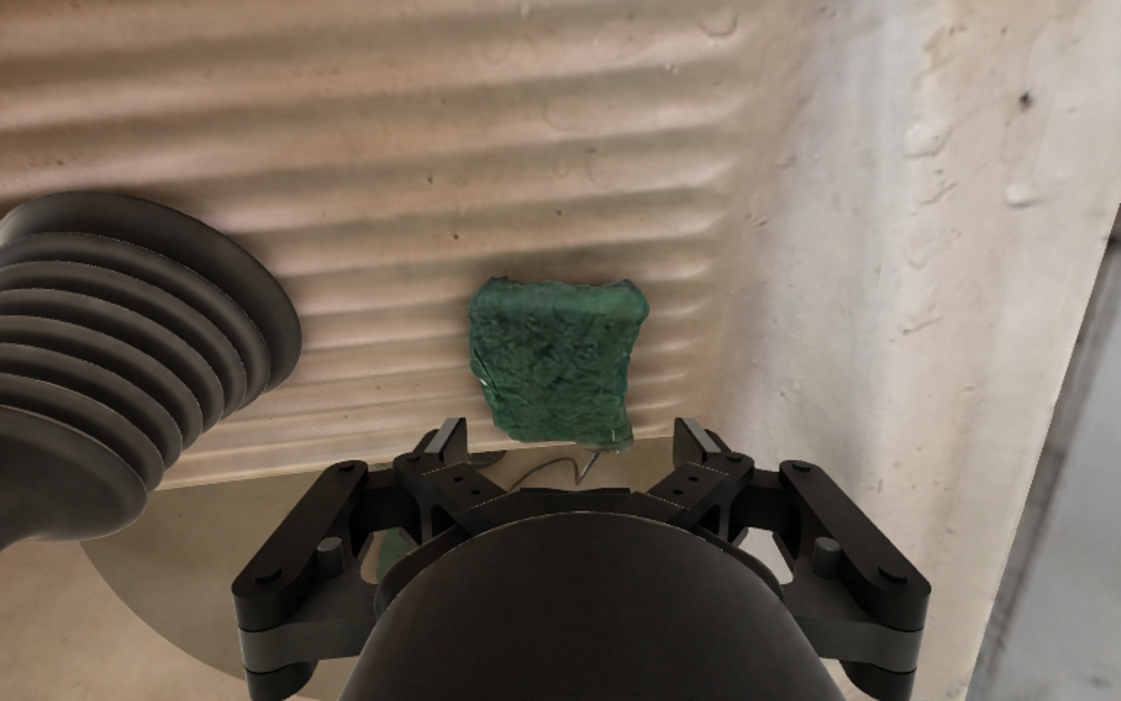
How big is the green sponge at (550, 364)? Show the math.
Real span ≈ 7.5 cm
Endpoints: (470, 363), (627, 366)
Span in the image = √((627 − 470)² + (366 − 363)²) = 157 px
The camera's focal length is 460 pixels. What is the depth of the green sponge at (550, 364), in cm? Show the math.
Depth = focal length × real span ÷ span in the image = 460 × 7.5 ÷ 157 = 22.0 cm
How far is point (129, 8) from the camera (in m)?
0.14
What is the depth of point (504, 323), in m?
0.20
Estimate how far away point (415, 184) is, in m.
0.18
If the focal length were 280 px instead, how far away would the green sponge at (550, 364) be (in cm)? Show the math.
Depth = focal length × real span ÷ span in the image = 280 × 7.5 ÷ 157 = 13.4 cm
